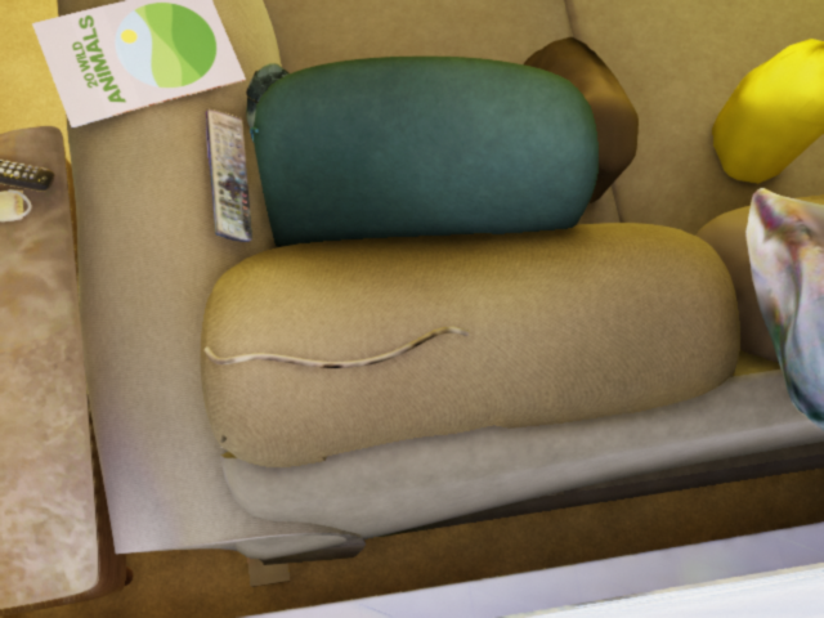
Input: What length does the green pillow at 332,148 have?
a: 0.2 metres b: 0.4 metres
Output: b: 0.4 metres
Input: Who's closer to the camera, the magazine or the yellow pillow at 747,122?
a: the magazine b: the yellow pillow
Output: a: the magazine
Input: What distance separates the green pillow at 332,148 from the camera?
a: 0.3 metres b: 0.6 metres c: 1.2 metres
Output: c: 1.2 metres
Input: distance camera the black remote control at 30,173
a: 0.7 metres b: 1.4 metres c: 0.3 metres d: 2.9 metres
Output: b: 1.4 metres
